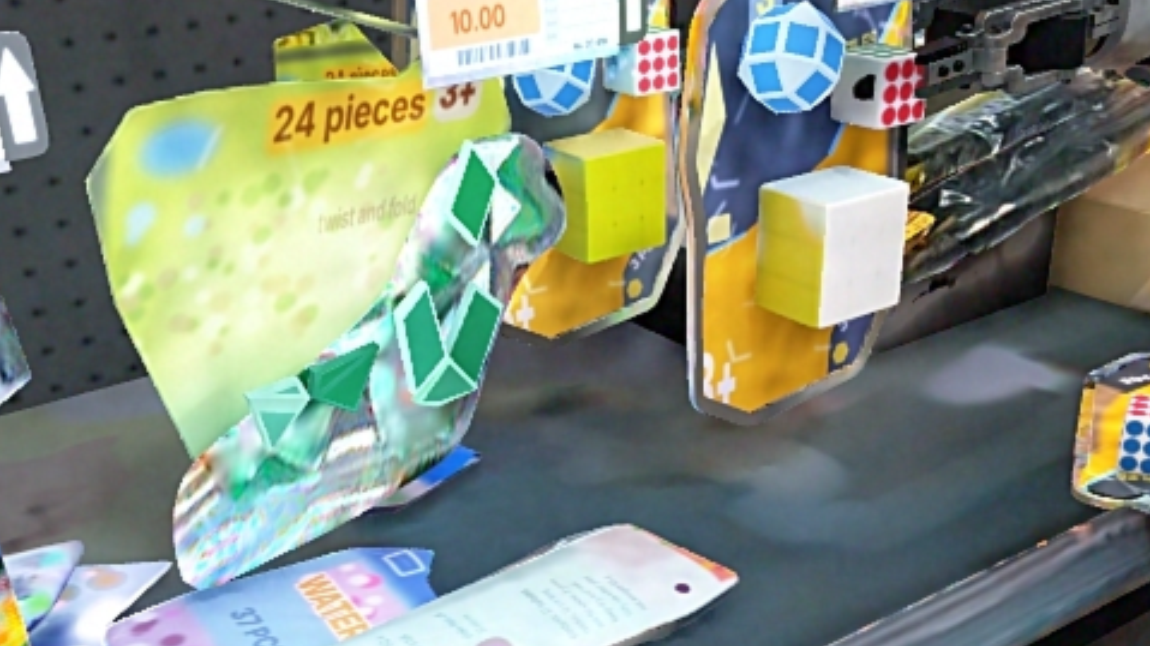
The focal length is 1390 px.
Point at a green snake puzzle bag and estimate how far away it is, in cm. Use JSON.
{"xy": [246, 241], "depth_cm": 58.4}
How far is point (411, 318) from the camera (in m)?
0.61
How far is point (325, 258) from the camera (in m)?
0.61
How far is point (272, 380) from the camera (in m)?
0.62
